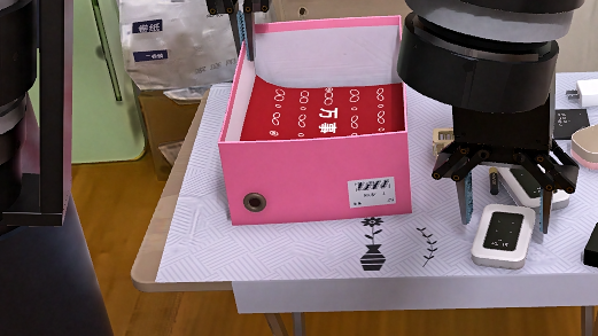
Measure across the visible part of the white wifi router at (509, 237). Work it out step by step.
Physical size ≈ 5.8 cm
Opposite edges: (477, 230), (530, 243)
Size in the image = sqrt((530 - 477)^2 + (243 - 230)^2) = 55 px
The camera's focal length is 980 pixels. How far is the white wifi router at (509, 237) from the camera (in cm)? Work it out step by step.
Distance from the camera = focal length * physical size / size in the image = 980 * 5.8 / 55 = 103.3 cm
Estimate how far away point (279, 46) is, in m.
1.276
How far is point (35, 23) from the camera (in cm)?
41.6
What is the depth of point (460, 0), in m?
0.414
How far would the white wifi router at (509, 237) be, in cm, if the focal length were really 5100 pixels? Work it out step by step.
Distance from the camera = focal length * physical size / size in the image = 5100 * 5.8 / 55 = 537.8 cm
